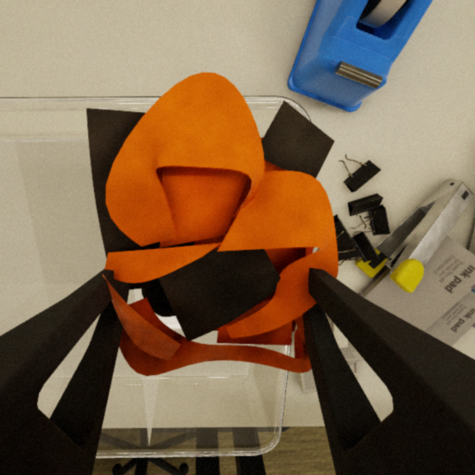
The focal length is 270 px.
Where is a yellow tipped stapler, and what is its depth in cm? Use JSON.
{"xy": [417, 251], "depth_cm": 18.8}
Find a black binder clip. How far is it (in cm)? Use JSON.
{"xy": [381, 218], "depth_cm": 20.8}
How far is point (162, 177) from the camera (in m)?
0.11
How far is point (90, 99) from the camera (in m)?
0.13
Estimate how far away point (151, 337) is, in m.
0.09
